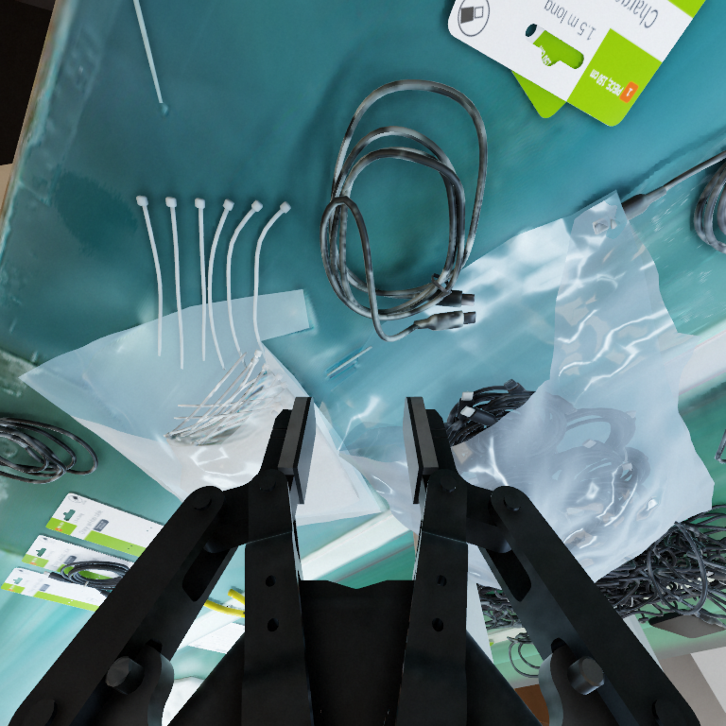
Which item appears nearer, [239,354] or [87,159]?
[87,159]

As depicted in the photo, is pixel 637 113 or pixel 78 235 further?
pixel 78 235

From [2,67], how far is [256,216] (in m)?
0.256

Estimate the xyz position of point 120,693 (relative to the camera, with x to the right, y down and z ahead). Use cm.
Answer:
(-5.3, 7.2, 7.6)

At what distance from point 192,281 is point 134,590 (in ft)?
0.634

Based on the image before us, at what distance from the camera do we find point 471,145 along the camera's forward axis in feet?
0.611

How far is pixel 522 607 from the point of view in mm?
98

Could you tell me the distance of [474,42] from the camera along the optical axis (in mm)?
159

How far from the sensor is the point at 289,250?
22.1cm

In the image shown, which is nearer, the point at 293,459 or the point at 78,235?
the point at 293,459

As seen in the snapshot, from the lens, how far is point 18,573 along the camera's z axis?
19.64 inches

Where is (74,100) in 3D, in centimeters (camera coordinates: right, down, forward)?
(-14.5, -13.2, 17.5)

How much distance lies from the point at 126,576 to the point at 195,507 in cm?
2.1

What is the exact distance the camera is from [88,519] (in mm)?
411

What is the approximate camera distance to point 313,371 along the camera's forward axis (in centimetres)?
28.0

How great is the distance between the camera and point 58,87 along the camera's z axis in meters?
0.172

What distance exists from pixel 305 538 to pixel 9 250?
397mm
